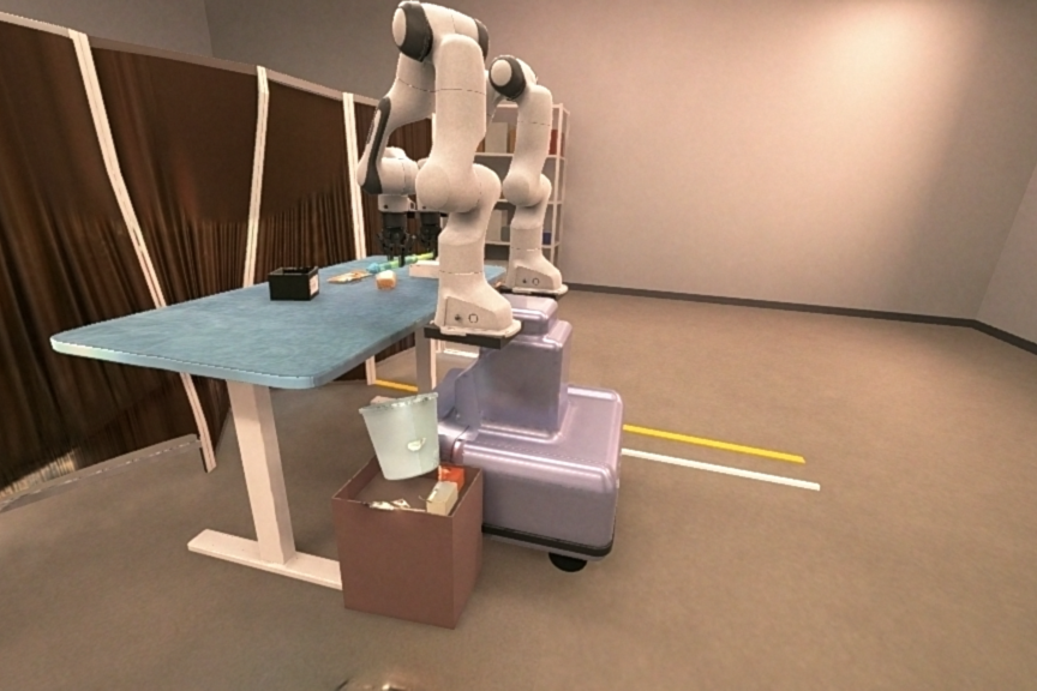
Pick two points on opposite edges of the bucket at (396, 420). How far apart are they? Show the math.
Real size ≈ 16.3 cm
Edges: (373, 445), (437, 430)
Size in the image = √((437 − 373)² + (445 − 430)²) = 66 px
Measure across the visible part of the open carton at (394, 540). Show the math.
Real size ≈ 40.1 cm
Edges: (336, 534), (482, 549)
Size in the image = √((482 − 336)² + (549 − 534)²) = 147 px
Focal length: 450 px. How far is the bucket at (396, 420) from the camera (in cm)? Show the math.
Distance = focal length × real size ÷ size in the image = 450 × 16.3 ÷ 66 = 111.1 cm
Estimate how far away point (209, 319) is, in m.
1.17
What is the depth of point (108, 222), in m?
1.38
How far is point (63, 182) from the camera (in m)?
1.28
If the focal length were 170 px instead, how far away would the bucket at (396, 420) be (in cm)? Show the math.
Distance = focal length × real size ÷ size in the image = 170 × 16.3 ÷ 66 = 42.0 cm
